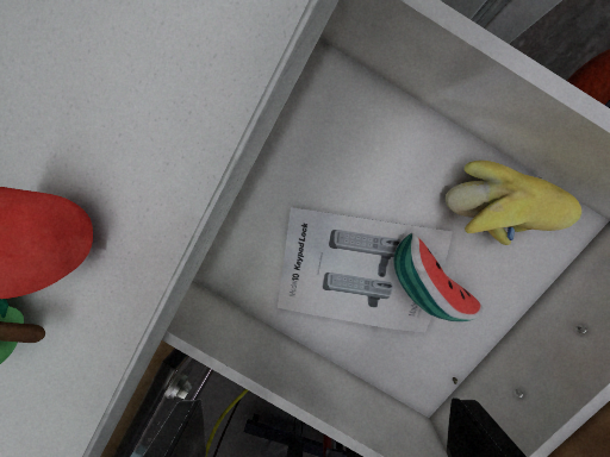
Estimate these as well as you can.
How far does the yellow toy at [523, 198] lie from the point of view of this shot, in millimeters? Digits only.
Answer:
202
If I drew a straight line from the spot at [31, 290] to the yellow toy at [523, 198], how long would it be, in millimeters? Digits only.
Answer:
376
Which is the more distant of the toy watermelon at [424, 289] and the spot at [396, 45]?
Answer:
toy watermelon at [424, 289]
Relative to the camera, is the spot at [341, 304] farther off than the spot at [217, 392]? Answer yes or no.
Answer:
no
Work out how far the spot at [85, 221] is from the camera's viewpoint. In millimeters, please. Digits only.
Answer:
115
